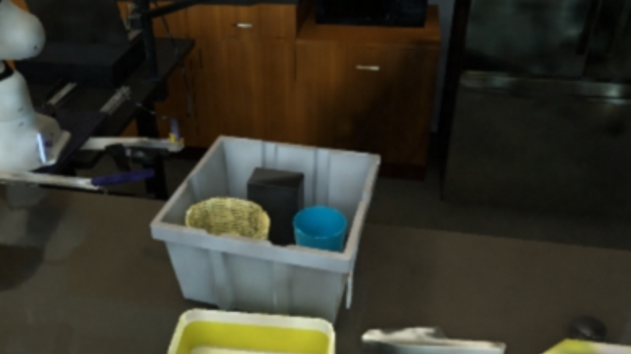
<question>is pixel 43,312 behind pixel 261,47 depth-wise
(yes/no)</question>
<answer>no</answer>
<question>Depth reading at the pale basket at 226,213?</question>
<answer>998 mm</answer>
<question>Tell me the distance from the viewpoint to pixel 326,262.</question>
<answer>820 mm</answer>
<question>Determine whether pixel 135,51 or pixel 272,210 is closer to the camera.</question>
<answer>pixel 272,210</answer>
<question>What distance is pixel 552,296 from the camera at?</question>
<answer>1005 mm</answer>
